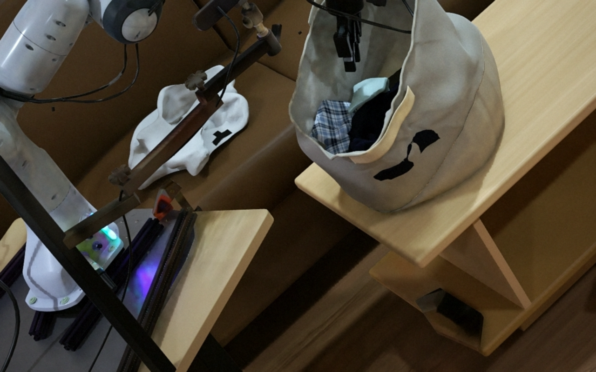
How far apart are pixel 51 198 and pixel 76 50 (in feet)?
3.79

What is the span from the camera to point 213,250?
2.85m

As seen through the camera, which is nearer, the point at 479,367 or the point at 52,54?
the point at 52,54

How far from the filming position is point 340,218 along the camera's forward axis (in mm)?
3784

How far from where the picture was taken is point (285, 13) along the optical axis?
4.03 m

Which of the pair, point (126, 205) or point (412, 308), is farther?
point (412, 308)

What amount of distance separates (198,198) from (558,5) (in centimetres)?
91.9

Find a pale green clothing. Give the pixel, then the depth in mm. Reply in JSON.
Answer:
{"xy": [378, 86], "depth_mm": 3157}

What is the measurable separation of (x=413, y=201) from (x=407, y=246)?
10.4 cm

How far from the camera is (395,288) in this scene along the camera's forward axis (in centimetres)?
354.3

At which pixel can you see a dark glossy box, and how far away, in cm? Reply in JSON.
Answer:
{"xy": [452, 321], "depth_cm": 335.0}

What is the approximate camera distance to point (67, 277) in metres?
2.85

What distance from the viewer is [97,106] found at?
13.014 feet

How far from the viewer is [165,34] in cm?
400.3

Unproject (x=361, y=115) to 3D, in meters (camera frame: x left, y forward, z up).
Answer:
(-0.126, 3.122, 0.142)

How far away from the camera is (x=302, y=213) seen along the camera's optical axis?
3.72 metres

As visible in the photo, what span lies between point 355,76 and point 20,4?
105.8 cm

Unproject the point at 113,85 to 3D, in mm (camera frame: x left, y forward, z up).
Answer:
(468, 3972, 256)

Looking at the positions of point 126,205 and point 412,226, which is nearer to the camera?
point 126,205
